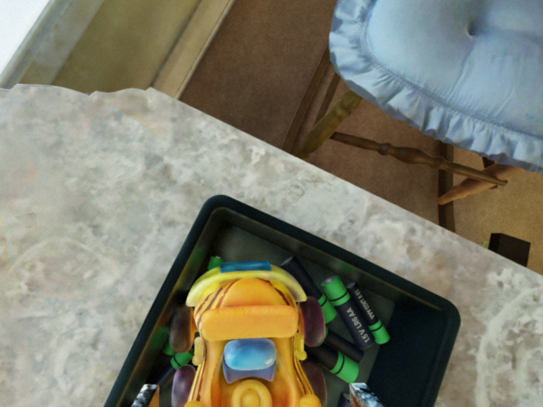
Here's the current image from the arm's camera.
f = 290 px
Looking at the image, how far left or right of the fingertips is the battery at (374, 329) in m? Right 0.088 meters
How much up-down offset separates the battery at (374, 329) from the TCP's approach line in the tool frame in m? Up 0.010 meters
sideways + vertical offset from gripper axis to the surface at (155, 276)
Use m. Left 0.072 meters, then up 0.044 meters
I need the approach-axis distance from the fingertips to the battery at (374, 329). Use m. 0.062 meters
